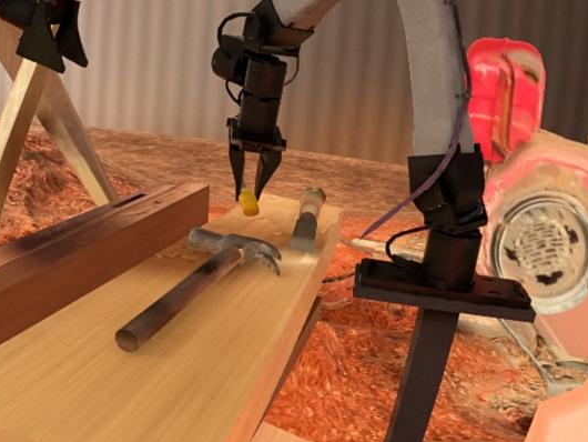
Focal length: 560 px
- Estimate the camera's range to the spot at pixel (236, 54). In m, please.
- 0.807 meters.
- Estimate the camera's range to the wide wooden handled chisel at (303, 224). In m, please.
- 0.803 meters.
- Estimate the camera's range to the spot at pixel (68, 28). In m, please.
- 0.886 meters.
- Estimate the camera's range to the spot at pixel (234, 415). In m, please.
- 0.375 meters.
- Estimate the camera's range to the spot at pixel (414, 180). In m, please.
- 0.608 meters.
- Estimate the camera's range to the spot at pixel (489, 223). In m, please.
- 1.043 meters.
